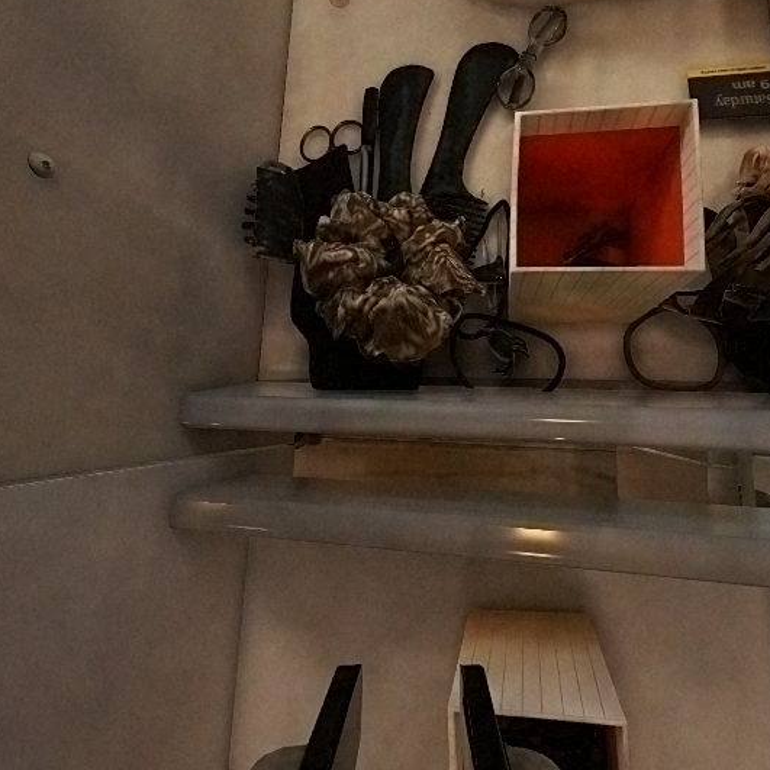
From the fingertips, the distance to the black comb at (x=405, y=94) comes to thirty-two centimetres.
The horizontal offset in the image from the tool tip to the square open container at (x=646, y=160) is eleven centimetres right.
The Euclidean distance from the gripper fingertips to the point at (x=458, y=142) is twenty-eight centimetres.
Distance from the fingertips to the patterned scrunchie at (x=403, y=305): fourteen centimetres.
